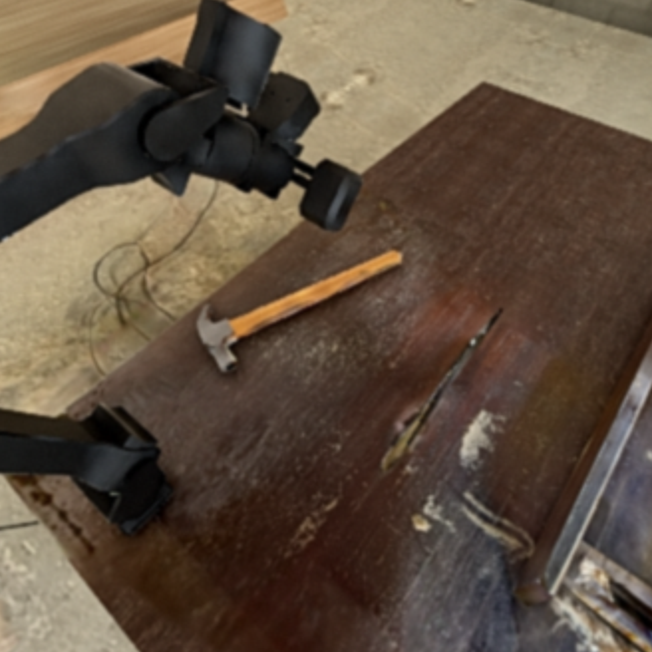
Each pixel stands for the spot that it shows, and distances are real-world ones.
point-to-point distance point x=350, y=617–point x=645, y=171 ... 41 inches.
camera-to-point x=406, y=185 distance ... 37 inches.
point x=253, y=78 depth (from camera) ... 14 inches.
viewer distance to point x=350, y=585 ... 21 inches.
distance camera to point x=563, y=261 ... 32 inches.
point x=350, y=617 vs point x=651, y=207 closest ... Point x=350, y=617.
